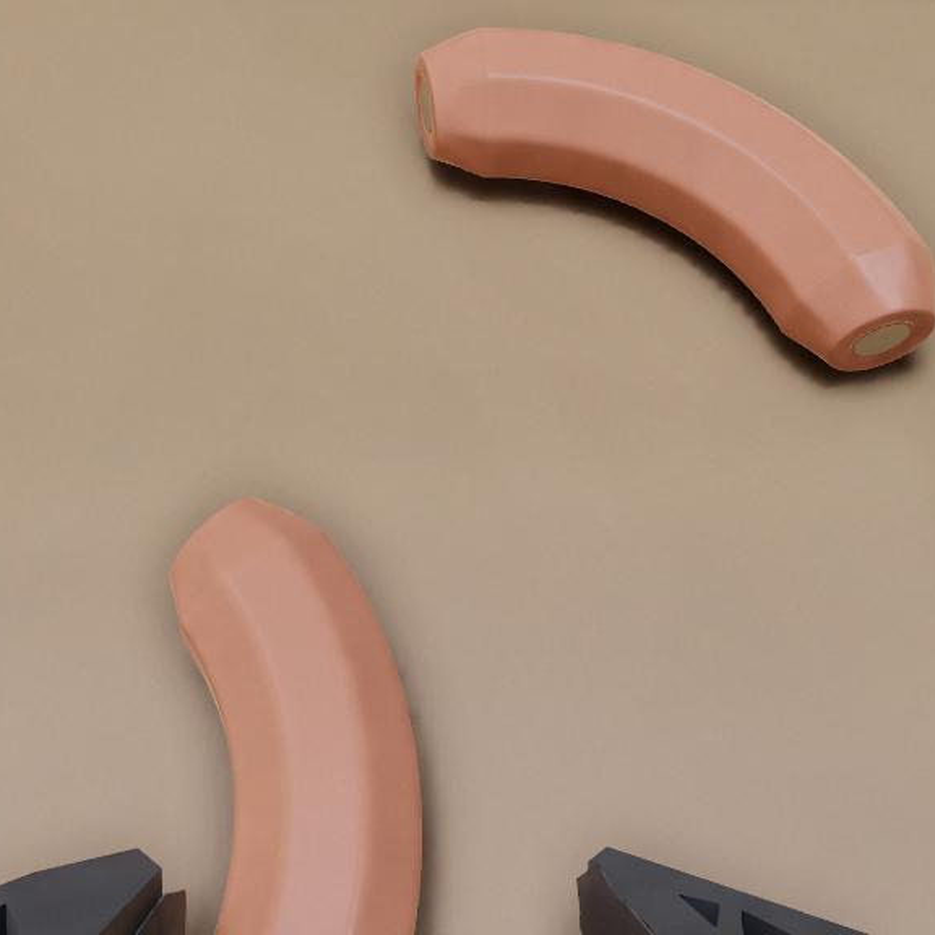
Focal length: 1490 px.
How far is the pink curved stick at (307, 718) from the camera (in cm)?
13.8
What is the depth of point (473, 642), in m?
0.157
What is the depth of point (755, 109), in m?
0.170
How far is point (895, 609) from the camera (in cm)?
16.1
